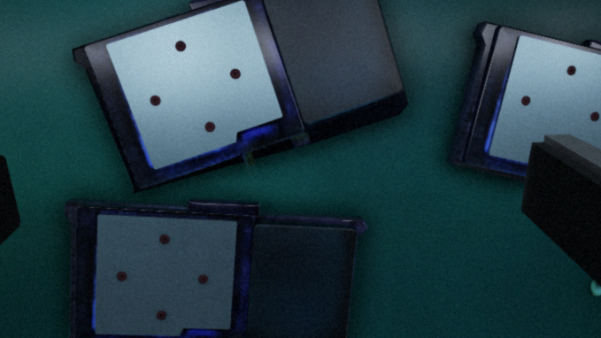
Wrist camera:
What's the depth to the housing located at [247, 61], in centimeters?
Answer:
The depth is 20 centimeters.
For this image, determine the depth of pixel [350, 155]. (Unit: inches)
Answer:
Looks like 9 inches.
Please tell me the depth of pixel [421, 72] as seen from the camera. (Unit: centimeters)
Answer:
I'd estimate 22 centimeters.
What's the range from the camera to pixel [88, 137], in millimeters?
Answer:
Estimated at 206 millimeters.
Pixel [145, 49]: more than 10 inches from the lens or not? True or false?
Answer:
false
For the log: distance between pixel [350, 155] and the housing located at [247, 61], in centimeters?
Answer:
I get 6 centimeters.
